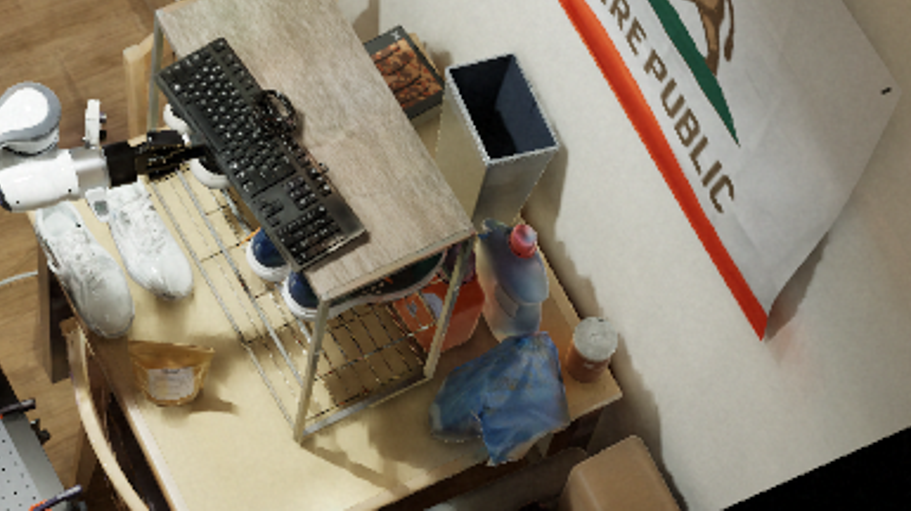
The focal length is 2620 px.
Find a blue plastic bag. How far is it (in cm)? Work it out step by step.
Position in the image: (512, 398)
Opposite edges: (444, 439), (560, 369)
Size in the image = sqrt((560 - 444)**2 + (439 - 369)**2) = 135 px
Physical size ~ 25.6 cm
Depth = focal length * physical size / size in the image = 2620 * 25.6 / 135 = 496.8 cm
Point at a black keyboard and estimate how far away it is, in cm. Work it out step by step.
Position in the image: (308, 197)
Opposite edges: (227, 177), (295, 127)
Size in the image = sqrt((295 - 227)**2 + (177 - 127)**2) = 84 px
Physical size ~ 14.9 cm
Depth = focal length * physical size / size in the image = 2620 * 14.9 / 84 = 464.7 cm
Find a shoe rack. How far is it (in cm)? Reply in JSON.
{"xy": [325, 72], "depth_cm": 458.0}
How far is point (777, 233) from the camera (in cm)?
417.6
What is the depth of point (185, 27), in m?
4.579
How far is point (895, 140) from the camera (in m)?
3.754
